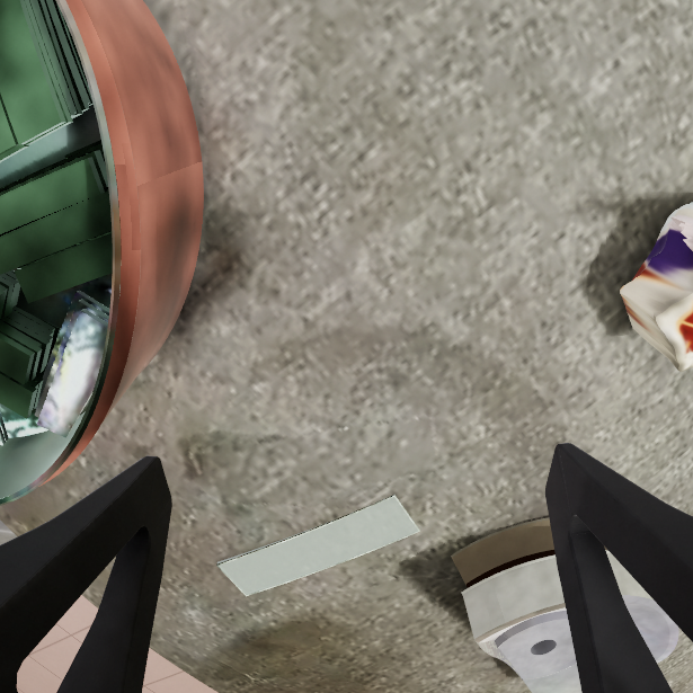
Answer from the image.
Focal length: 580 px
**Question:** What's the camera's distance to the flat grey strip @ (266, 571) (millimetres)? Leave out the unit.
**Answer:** 267

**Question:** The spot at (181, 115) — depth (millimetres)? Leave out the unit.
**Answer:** 176

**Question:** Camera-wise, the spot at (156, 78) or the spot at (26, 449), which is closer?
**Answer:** spot at (156, 78)

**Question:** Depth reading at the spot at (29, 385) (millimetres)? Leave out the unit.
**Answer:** 181

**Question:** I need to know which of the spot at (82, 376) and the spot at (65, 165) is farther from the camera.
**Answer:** spot at (82, 376)

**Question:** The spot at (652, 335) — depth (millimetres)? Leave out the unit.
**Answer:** 196

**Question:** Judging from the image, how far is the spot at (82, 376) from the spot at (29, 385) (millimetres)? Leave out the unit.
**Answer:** 22

